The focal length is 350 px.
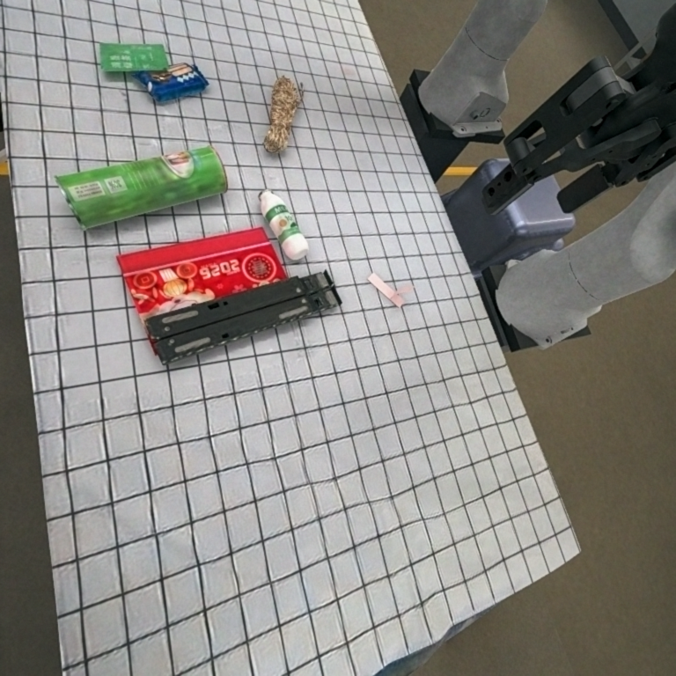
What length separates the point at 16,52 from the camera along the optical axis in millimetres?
514

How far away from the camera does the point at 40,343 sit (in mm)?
414

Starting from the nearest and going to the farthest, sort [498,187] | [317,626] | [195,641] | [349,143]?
[498,187]
[195,641]
[317,626]
[349,143]

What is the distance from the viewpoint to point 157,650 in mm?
365

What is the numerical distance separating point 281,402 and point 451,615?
0.371 m

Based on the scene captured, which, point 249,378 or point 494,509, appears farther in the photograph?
point 494,509

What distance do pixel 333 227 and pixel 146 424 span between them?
16.39 inches

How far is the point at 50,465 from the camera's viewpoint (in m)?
0.383

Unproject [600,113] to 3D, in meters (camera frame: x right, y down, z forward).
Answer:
(0.138, -0.118, 0.183)

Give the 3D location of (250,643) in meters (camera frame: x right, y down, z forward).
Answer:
(-0.099, 0.346, 0.393)

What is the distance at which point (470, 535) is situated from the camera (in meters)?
0.517

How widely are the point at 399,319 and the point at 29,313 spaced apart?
0.508m

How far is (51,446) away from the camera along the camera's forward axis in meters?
0.388

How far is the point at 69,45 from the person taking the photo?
0.546m

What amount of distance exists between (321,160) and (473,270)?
1.536 feet

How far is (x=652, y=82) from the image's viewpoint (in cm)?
18.0

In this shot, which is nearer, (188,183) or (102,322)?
(102,322)
